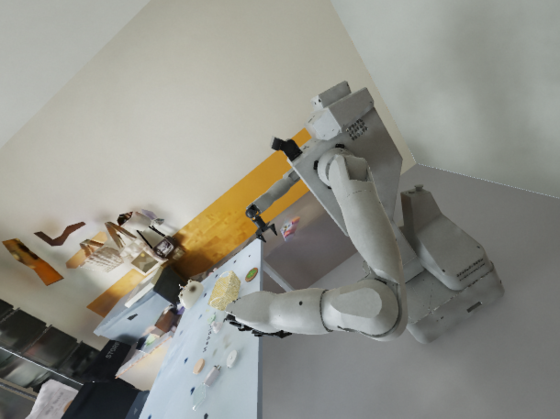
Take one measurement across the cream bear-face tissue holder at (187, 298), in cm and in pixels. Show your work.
Actual size ≈ 18.1 cm
Opposite edges: (191, 279), (191, 306)
Size in pixels = 306 - 279 = 27 px
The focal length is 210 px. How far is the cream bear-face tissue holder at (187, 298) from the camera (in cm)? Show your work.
Distance = focal length × actual size / size in pixels = 210 × 18.1 / 27 = 140.8 cm
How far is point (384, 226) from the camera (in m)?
0.527
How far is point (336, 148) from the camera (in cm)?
82.9
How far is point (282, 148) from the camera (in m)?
0.861
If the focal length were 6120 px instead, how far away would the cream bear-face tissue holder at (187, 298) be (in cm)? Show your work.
Distance = focal length × actual size / size in pixels = 6120 × 18.1 / 27 = 4102.7 cm
